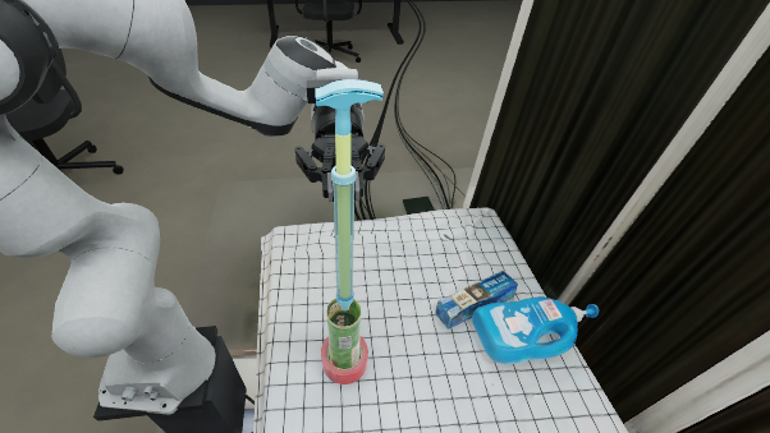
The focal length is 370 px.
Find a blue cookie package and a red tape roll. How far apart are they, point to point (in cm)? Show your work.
Blue cookie package: pixel (462, 309), depth ~ 85.4 cm
Red tape roll: pixel (354, 374), depth ~ 75.1 cm
Difference across the image ~ 27.1 cm
Depth difference = 85.4 - 75.1 = 10.3 cm
Distance = sqrt(difference across the image**2 + depth difference**2) = sqrt(27.1**2 + 10.3**2) = 29.0 cm
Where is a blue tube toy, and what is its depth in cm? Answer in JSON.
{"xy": [353, 92], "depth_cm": 37.6}
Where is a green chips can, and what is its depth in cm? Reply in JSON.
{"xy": [340, 354], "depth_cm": 72.0}
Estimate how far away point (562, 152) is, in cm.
118.4
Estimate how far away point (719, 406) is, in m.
0.71
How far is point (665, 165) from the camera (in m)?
0.94
